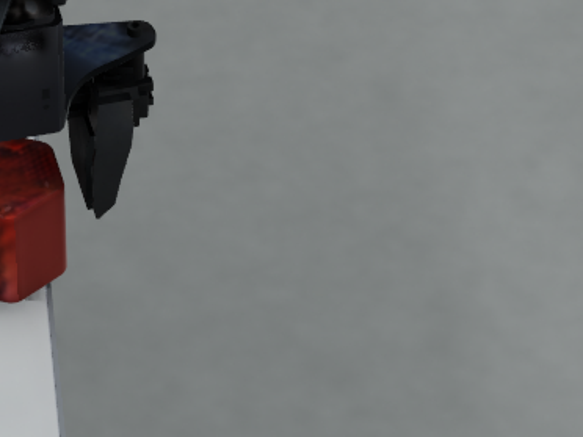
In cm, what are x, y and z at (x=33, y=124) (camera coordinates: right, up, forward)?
(-8.0, 2.9, 90.7)

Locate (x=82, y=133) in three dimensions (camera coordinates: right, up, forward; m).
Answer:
(-0.068, 0.028, 0.955)

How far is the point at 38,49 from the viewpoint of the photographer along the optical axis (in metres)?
0.89

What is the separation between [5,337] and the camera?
971mm

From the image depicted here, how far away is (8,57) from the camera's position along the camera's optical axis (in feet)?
2.90

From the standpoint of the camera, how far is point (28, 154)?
974 millimetres

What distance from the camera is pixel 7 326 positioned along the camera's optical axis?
3.196 ft

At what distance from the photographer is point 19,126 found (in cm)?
90.6

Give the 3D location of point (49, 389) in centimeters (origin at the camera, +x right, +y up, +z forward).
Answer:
(-7.9, -5.6, 95.5)

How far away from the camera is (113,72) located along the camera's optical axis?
94.5cm

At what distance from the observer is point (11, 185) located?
3.161ft

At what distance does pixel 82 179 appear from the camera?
972mm
